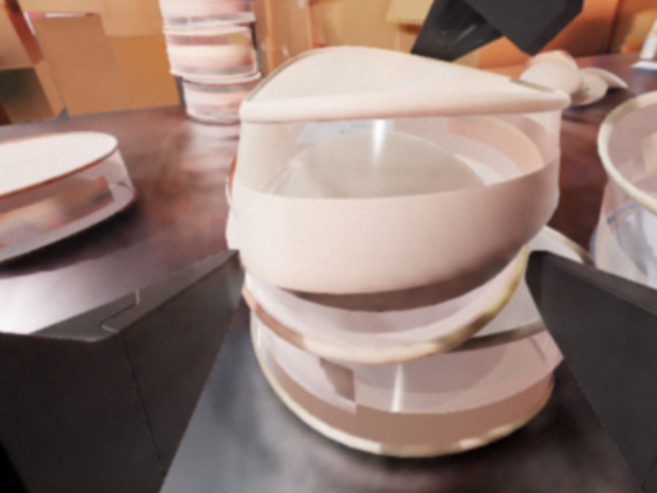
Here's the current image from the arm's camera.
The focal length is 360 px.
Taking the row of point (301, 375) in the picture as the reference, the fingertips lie above it.
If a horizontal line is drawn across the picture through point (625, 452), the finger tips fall above it.
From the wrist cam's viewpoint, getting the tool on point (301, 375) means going down.
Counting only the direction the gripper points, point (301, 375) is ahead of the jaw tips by 1.4 centimetres.
